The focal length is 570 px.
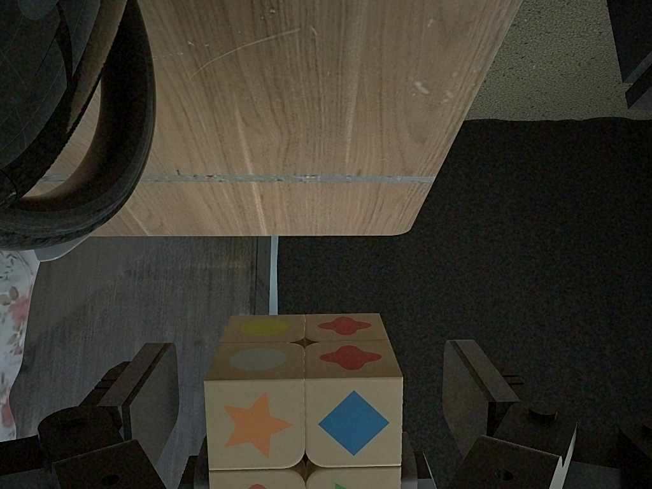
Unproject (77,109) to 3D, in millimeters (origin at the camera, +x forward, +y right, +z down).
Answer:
(224, -97, -53)

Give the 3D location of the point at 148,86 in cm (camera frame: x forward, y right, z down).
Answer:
(32.6, -10.2, -9.1)

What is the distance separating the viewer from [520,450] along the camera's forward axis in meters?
0.09

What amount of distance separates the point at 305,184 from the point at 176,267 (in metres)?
1.46

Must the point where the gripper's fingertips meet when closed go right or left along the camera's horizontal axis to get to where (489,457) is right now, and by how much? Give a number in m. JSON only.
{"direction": "right", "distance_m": 0.028}

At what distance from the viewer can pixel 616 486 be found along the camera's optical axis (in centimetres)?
9.9

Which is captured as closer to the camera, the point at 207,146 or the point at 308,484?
the point at 308,484

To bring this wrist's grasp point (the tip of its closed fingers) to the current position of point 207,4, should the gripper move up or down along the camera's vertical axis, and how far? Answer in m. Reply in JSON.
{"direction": "up", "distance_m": 0.200}

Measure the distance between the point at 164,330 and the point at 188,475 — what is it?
1.90 m

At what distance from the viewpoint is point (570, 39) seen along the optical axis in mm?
1765

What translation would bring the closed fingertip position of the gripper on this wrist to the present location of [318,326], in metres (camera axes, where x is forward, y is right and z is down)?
(0.023, 0.002, -0.009)

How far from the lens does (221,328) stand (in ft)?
6.51

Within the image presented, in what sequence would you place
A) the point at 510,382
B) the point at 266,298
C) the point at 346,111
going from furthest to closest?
the point at 266,298
the point at 346,111
the point at 510,382

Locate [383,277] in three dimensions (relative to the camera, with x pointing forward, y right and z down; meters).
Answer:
(2.009, 0.203, 0.118)

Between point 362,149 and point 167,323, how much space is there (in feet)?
5.08

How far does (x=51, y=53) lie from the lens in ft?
0.64

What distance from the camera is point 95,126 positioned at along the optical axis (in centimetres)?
55.1

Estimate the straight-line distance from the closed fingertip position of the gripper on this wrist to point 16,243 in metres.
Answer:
0.15

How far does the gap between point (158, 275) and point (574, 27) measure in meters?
1.58

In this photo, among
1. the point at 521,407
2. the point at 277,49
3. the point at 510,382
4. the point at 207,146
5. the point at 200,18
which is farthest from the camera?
the point at 207,146

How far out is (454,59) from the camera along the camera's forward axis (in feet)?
1.50

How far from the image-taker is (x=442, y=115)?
0.54m

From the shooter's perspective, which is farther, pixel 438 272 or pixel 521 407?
pixel 438 272

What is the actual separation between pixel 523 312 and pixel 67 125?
6.408 feet

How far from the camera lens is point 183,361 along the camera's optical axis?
1.95 metres

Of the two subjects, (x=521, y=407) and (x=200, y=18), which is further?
(x=200, y=18)

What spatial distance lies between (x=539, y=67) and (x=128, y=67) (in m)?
1.85
